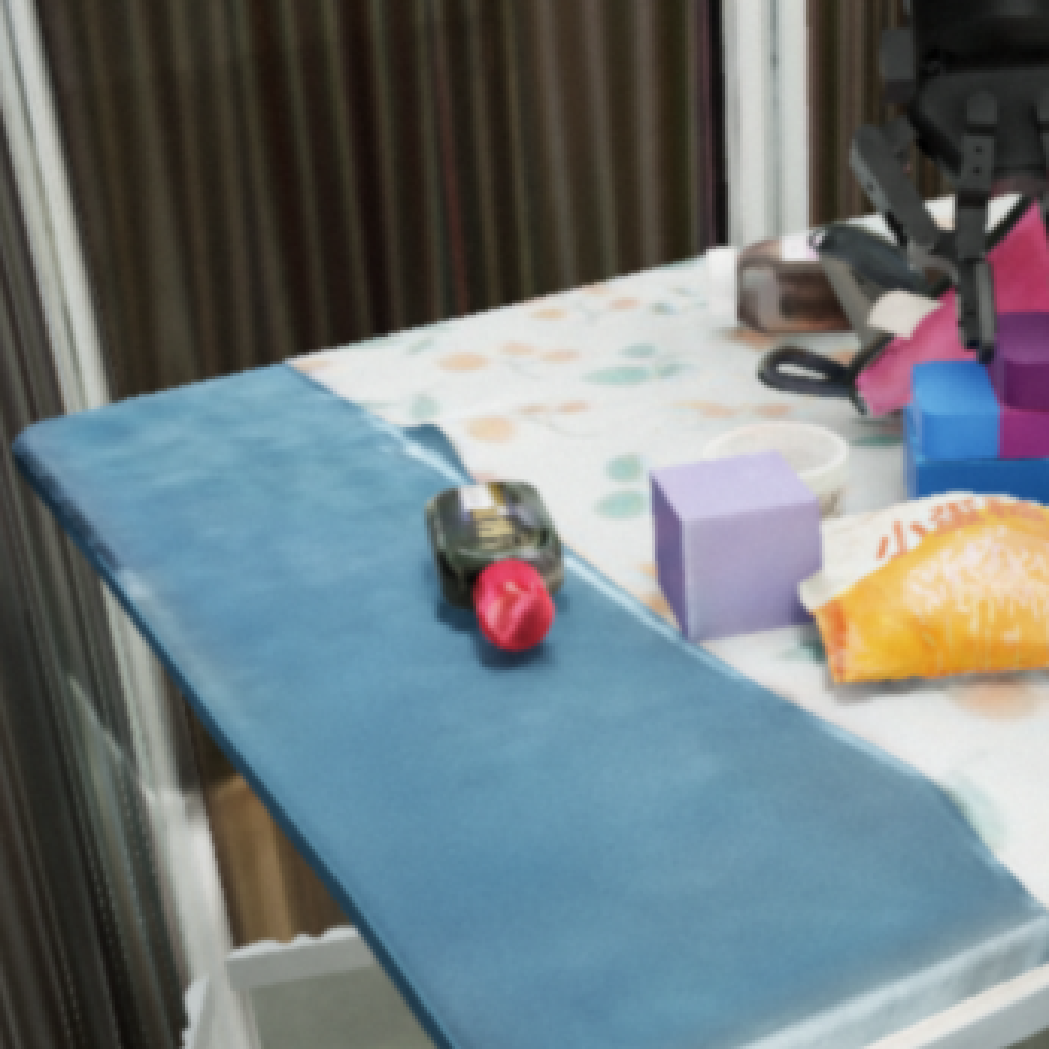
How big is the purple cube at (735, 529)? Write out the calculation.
True size ≈ 6.9 cm
Opposite edges: (723, 457), (752, 632)
Size in the image = √((752 − 723)² + (632 − 457)²) = 177 px
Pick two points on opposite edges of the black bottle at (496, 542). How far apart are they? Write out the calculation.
True size ≈ 5.0 cm
Opposite edges: (431, 555), (557, 531)
Size in the image = √((557 − 431)² + (555 − 531)²) = 128 px
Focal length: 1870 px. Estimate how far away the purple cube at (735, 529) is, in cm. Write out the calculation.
Distance = focal length × true size / size in the image = 1870 × 6.9 / 177 = 72.9 cm
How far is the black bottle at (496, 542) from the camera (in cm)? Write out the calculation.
Distance = focal length × true size / size in the image = 1870 × 5.0 / 128 = 73.0 cm
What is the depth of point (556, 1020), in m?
0.51
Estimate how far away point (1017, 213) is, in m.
0.85
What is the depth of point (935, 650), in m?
0.64
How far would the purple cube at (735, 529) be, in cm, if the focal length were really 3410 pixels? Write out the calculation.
Distance = focal length × true size / size in the image = 3410 × 6.9 / 177 = 132.9 cm
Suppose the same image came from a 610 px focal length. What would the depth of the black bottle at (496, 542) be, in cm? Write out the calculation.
Distance = focal length × true size / size in the image = 610 × 5.0 / 128 = 23.8 cm
